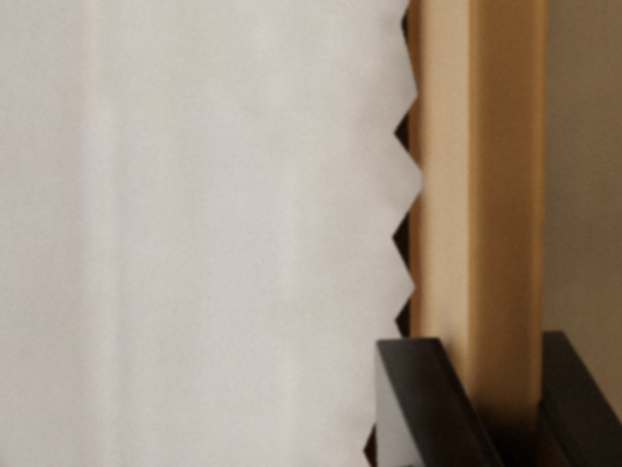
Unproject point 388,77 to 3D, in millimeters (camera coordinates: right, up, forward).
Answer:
(9, 18, 182)

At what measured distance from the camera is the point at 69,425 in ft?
0.670

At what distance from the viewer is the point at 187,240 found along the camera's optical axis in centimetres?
19.5

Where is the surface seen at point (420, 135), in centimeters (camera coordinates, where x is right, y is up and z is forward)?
(1.3, 1.2, 18.4)

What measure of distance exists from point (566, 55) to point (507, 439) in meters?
0.079

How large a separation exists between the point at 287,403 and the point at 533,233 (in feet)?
0.204

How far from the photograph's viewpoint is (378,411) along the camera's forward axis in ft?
0.553

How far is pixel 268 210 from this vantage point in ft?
0.629

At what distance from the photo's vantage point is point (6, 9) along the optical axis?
0.187 metres

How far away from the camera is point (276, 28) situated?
18.4 cm

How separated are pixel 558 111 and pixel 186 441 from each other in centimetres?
6.9

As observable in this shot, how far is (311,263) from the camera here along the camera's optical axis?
7.58 inches

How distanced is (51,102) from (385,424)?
6.1 centimetres

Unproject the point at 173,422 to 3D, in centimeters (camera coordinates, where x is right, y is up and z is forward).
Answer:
(-1.8, -2.5, 20.3)

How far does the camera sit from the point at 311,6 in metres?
0.182

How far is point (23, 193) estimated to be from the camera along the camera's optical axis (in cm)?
19.4
